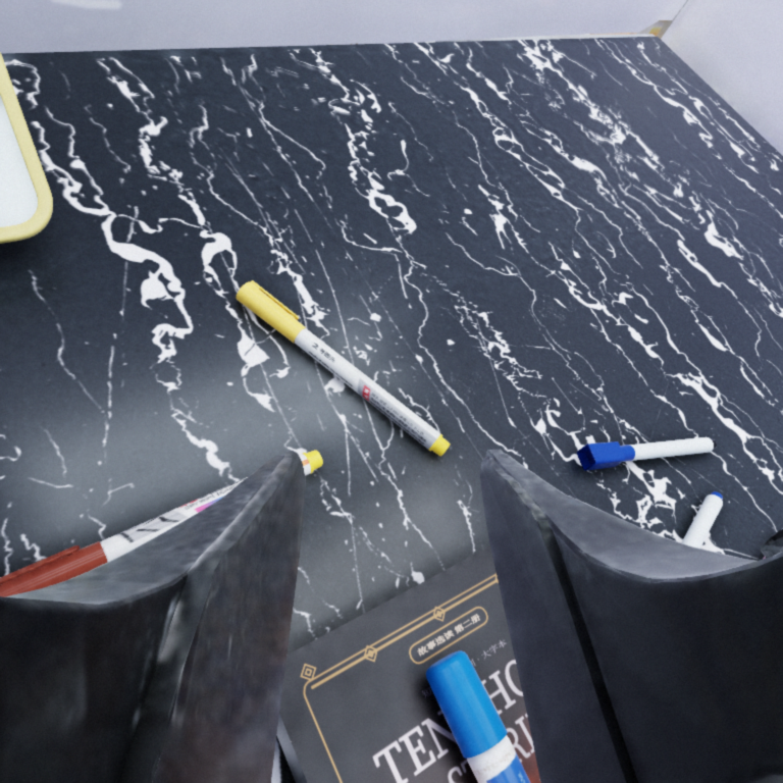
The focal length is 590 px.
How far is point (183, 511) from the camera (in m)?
0.250
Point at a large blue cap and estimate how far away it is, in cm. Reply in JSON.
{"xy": [465, 710], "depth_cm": 21.6}
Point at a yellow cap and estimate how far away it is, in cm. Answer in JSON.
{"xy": [271, 313], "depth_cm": 31.8}
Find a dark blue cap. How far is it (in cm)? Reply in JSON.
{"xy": [602, 459], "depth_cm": 33.8}
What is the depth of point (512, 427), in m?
0.345
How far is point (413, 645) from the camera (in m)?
0.241
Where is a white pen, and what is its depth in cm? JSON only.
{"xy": [399, 411], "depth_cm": 31.3}
